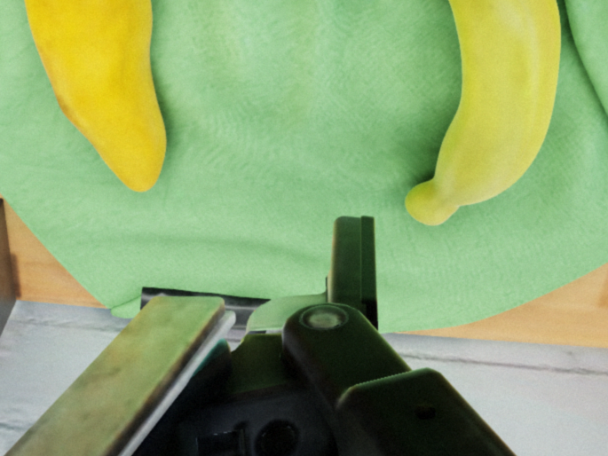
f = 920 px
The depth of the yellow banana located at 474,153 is 10.6 inches.
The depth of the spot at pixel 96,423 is 3.8 inches.
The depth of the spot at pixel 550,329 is 14.0 inches.
